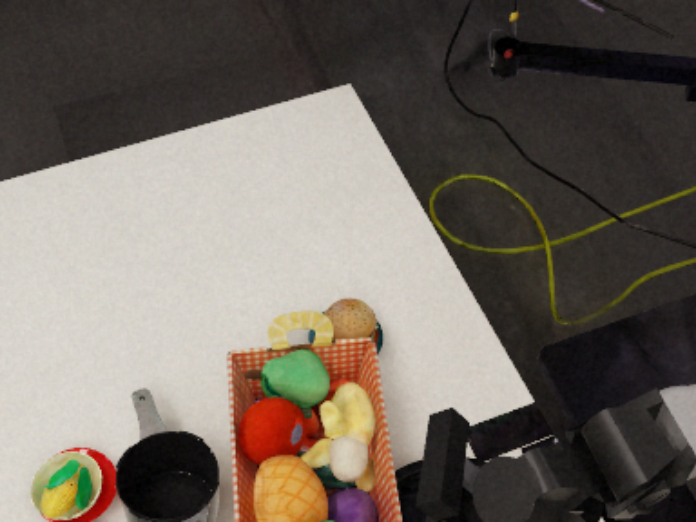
For this image, determine the depth of point <283, 269>. Use a full sentence. -> Seen from the camera, point <283, 269> lies at a depth of 1.40 m.
Straight-line distance, the banana plush toy @ <359, 415> to the red plush toy @ <280, 417>? Use a full sentence. -> The banana plush toy @ <359, 415> and the red plush toy @ <280, 417> are 0.09 m apart.
Find the distance between the black pot without lid @ <153, 473> and the camera. Use a full sentence. -> From the lens, the black pot without lid @ <153, 473> is about 1.22 m away.
Taking 0.7 m as the threshold, is the banana plush toy @ <359, 415> beyond it from the camera? -> Yes
